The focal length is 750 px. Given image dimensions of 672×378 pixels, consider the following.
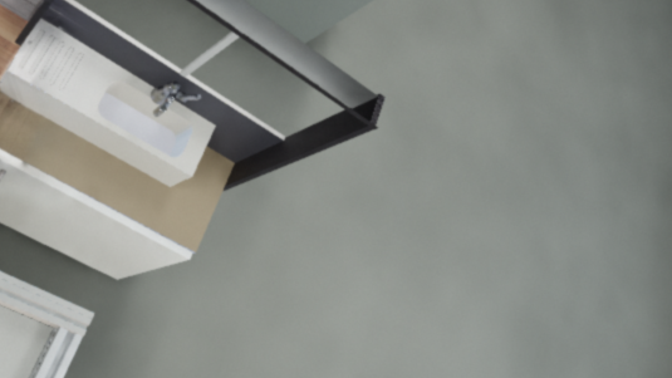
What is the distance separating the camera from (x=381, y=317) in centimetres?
219.6

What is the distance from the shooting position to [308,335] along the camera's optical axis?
6.703 ft

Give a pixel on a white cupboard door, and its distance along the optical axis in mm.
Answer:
(43,219), 1486 mm

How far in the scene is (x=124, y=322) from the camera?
176.5 centimetres

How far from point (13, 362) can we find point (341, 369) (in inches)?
42.06

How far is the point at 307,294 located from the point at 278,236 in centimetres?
17.9

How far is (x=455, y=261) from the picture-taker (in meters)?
2.41

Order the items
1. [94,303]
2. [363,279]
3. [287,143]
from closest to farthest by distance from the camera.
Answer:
[287,143]
[94,303]
[363,279]

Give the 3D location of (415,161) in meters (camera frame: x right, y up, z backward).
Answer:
(0.254, 0.090, -2.391)

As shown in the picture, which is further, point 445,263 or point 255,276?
point 445,263

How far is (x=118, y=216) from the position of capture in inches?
53.09

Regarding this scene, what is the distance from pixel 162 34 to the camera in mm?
1958

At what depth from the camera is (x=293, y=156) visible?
1275 millimetres

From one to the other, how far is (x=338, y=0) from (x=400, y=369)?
107.8 cm

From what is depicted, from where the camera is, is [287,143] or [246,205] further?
[246,205]

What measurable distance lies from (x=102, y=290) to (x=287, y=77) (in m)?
0.81

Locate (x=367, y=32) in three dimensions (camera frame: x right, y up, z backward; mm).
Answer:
(101, 507, -2379)

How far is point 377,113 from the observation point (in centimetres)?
112.7
